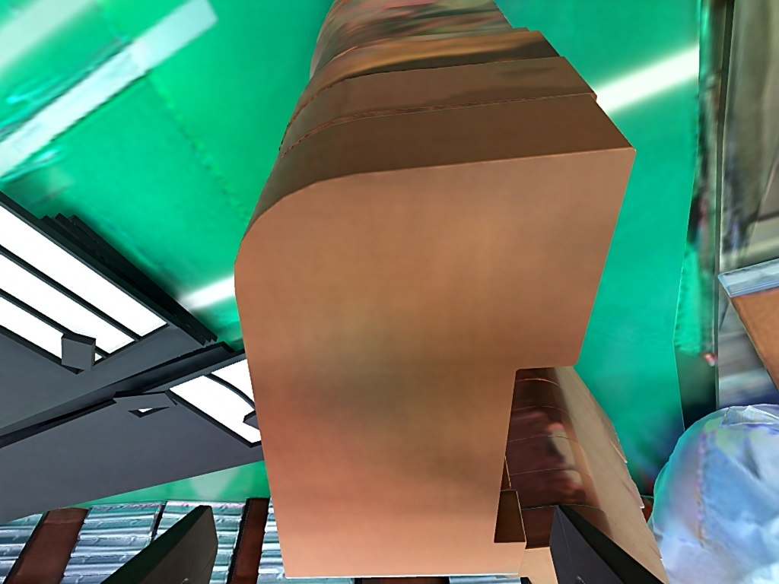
**Pixel (52, 310): nearer than 6 in to the end effector's fingertips? (Y/N)**
N

**Which side of the fingers is pixel (700, 448) on, and how far over, in inches? Positive means right.**
8.2

**how far is pixel (195, 455) off the gripper centerline, left or right, in inches? Count right as positive.**
-5.9

